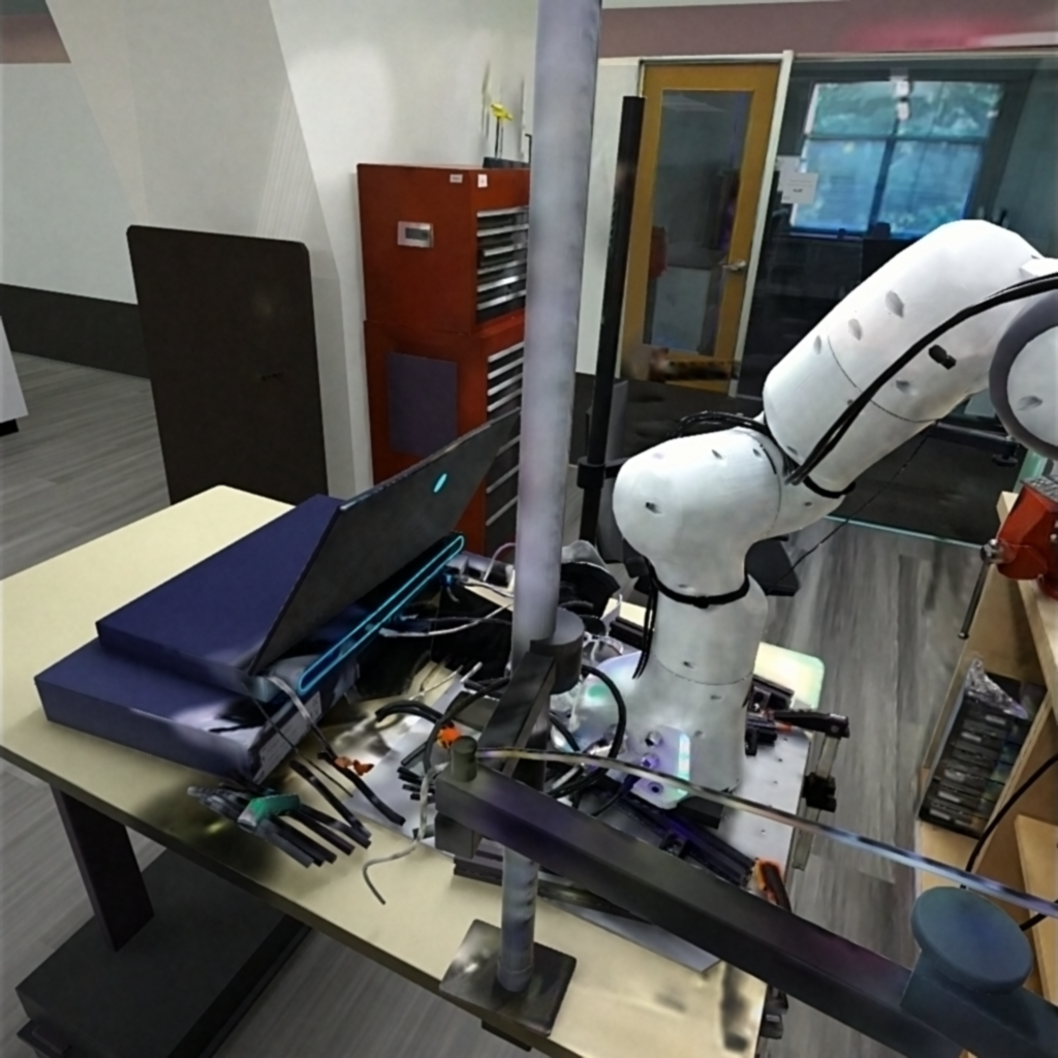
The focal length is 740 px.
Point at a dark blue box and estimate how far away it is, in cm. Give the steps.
Position in the image: (114, 680)
Edge pixels: (44, 669), (289, 751)
Apparent span = √((289 − 44)² + (751 − 669)²) = 258 px
Actual span ≈ 31.3 cm
Depth = focal length × actual span / apparent span = 740 × 31.3 / 258 = 89.8 cm
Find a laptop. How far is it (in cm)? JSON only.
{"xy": [305, 577], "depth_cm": 73.2}
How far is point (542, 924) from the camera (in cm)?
69.3
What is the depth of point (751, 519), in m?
0.646
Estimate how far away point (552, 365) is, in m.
0.376
